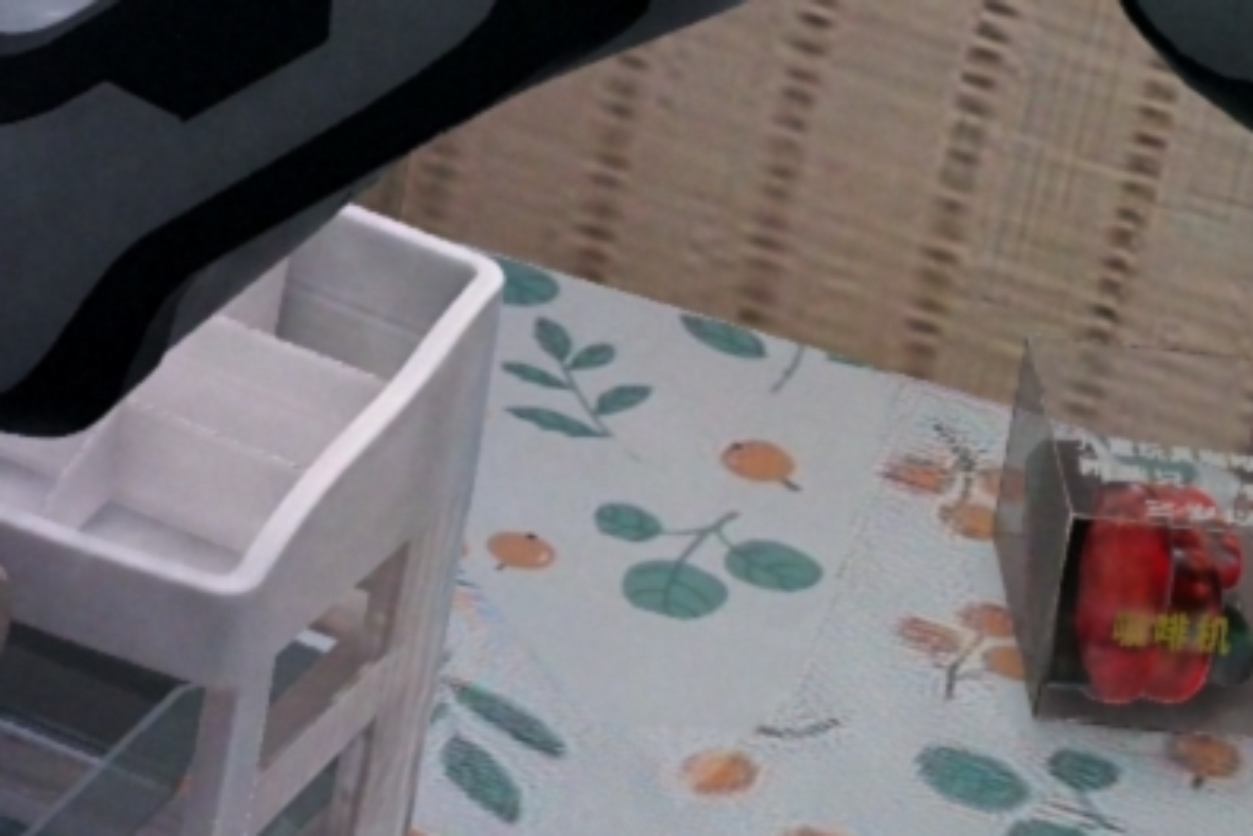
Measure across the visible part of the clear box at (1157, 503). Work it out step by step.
Actual size ~ 13.1 cm
Opposite edges: (1133, 731), (1175, 348)
Size in pixels = sqrt((1175 - 1133)**2 + (731 - 348)**2) = 385 px
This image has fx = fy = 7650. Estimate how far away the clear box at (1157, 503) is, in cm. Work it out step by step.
Distance = focal length * actual size / size in pixels = 7650 * 13.1 / 385 = 260.3 cm
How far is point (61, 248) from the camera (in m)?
1.67
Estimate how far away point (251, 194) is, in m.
1.65
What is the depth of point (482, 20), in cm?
160.1
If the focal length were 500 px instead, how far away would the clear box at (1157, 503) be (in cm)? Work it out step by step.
Distance = focal length * actual size / size in pixels = 500 * 13.1 / 385 = 17.0 cm
